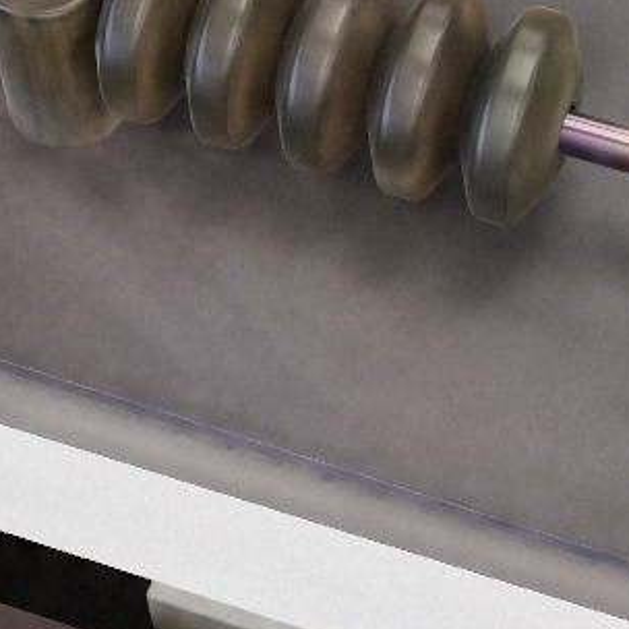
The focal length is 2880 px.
depth of pixel <584, 164> = 41.7 cm
true distance the score bead seen at <454, 40> to pixel <464, 150> = 1.5 cm
distance from camera to the score bead seen at <454, 40> = 38.8 cm
pixel <464, 150> camera depth = 39.0 cm
pixel <447, 79> range from camera = 38.8 cm
pixel <280, 298> camera range = 40.8 cm
distance from camera to pixel <224, 280> = 41.0 cm
